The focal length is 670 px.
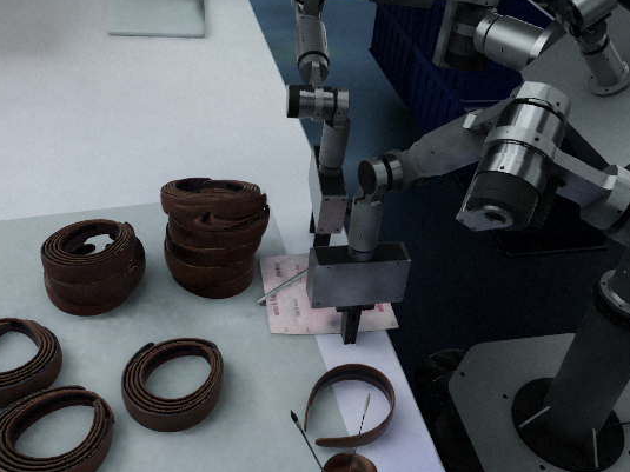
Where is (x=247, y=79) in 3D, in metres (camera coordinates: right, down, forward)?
(-0.176, -0.412, 1.757)

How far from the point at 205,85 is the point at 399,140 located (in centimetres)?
150.1

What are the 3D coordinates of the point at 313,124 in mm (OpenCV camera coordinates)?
(-5, -520, 3102)

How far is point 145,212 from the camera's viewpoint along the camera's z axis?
1279 millimetres

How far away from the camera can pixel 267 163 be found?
4.764 ft

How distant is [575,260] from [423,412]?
38.71 inches

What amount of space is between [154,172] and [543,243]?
159.2 centimetres

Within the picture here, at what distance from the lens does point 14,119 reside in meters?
1.501

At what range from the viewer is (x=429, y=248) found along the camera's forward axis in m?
2.452

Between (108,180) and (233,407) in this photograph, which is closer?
(233,407)

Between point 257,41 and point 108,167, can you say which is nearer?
point 108,167

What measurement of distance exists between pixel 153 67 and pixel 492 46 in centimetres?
94.1

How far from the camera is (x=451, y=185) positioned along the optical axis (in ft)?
9.181

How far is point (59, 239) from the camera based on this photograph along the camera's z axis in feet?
3.490

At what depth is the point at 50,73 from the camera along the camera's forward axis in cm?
168.6

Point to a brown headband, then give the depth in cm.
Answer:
(380, 379), 97.1 cm

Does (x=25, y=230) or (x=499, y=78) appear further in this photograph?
(x=499, y=78)

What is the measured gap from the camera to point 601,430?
1.483 meters
